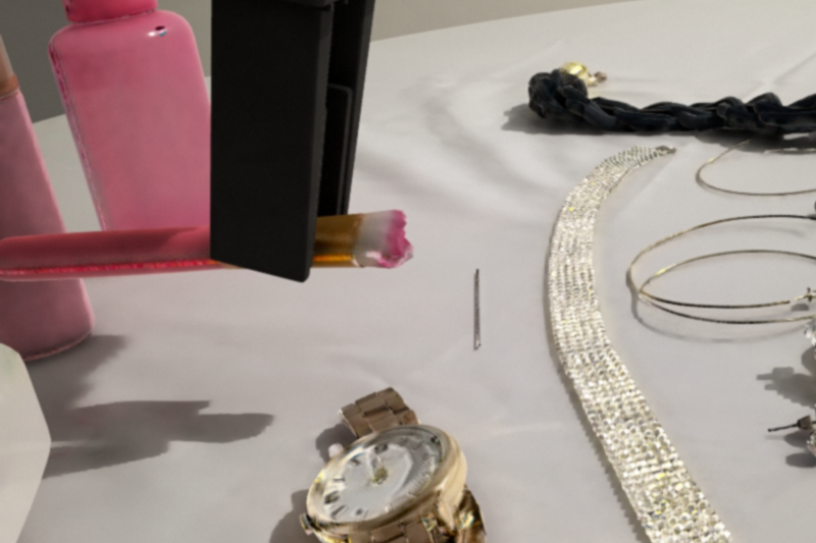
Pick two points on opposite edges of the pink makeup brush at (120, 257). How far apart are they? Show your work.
True size: about 1.2 cm
Endpoints: (119, 230), (122, 276)
Apparent size = sqrt((122 - 119)^2 + (276 - 230)^2) = 46 px
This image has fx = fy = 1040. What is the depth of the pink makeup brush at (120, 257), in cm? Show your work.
Depth = focal length * true size / apparent size = 1040 * 1.2 / 46 = 27.1 cm
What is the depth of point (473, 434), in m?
0.253
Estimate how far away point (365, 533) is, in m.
0.203
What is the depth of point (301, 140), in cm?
22.5
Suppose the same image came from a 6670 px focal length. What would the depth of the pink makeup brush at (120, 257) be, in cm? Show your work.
Depth = focal length * true size / apparent size = 6670 * 1.2 / 46 = 174.0 cm
